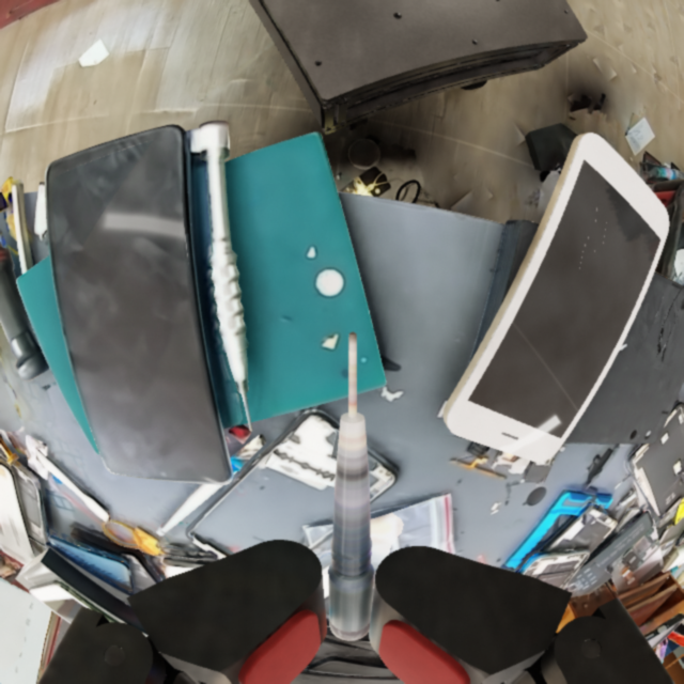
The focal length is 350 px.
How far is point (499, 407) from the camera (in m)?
0.15
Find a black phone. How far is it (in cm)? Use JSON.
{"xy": [164, 384], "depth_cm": 13.4}
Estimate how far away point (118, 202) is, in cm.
11.1
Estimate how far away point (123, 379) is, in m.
0.13
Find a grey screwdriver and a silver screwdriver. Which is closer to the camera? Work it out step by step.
Grey screwdriver: pixel (355, 524), depth ~ 8.3 cm
Silver screwdriver: pixel (232, 315), depth ~ 12.6 cm
Compare the depths: 8.3 < 12.6
Closer to the camera: grey screwdriver
